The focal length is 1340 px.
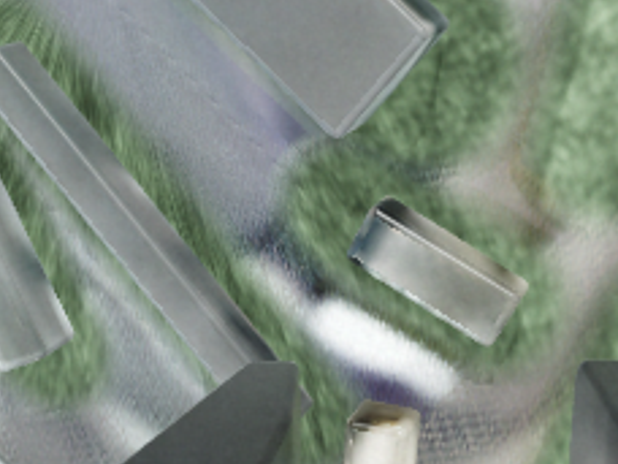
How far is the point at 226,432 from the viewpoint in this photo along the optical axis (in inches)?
3.54

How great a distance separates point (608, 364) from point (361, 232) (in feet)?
0.25

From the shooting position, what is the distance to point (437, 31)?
0.17 meters

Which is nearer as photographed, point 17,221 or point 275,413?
point 275,413

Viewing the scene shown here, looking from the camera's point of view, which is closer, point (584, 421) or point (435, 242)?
point (584, 421)

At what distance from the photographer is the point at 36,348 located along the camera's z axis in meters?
0.20

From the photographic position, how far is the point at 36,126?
0.626ft

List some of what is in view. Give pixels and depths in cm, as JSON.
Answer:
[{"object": "small grey metal block", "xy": [397, 245], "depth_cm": 17.8}, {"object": "dark grey metal bar", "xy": [193, 286], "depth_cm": 19.0}, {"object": "silvery metal bar", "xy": [31, 321], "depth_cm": 19.8}]

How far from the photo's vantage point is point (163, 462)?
0.277 feet

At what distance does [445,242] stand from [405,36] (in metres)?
0.03

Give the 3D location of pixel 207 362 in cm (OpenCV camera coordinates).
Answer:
(-1.4, 1.8, 19.1)

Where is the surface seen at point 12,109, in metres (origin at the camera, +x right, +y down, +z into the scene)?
(-0.041, -0.017, 0.192)

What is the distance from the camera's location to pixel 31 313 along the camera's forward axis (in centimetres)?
19.9

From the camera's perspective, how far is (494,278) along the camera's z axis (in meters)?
0.18

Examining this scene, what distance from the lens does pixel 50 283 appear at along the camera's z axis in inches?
8.08

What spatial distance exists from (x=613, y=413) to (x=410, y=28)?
0.08 metres

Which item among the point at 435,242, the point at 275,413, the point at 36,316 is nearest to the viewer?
the point at 275,413

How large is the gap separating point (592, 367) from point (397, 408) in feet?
0.29
